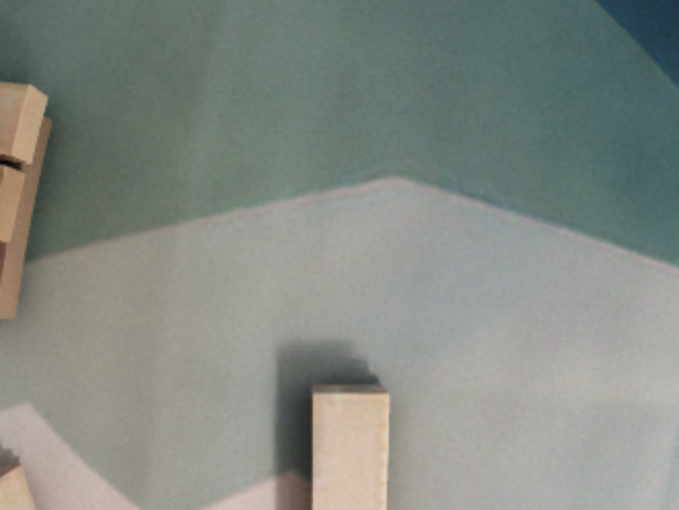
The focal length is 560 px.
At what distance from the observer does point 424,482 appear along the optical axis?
189 millimetres

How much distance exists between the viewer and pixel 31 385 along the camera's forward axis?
184 millimetres

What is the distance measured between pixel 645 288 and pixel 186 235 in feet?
0.57

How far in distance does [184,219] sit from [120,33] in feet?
0.26

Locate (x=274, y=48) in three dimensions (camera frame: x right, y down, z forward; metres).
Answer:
(-0.023, -0.075, 0.193)

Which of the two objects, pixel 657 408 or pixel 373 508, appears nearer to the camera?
pixel 373 508

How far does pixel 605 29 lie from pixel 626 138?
47 mm

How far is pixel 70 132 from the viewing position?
0.618 ft

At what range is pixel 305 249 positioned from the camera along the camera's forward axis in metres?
0.19

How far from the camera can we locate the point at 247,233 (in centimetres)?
19.0

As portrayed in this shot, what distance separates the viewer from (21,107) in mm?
158

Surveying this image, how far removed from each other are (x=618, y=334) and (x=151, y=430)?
6.93 inches

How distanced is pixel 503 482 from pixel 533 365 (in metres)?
0.04

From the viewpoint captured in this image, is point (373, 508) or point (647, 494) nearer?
point (373, 508)

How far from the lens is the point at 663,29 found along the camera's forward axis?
20.2cm

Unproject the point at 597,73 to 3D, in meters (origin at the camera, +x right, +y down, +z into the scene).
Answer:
(0.103, -0.072, 0.199)

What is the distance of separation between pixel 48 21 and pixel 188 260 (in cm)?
11.5

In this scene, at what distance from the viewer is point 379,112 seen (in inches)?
7.63

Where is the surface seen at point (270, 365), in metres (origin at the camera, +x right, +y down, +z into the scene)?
(-0.023, 0.038, 0.188)

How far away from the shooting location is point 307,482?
18.7cm
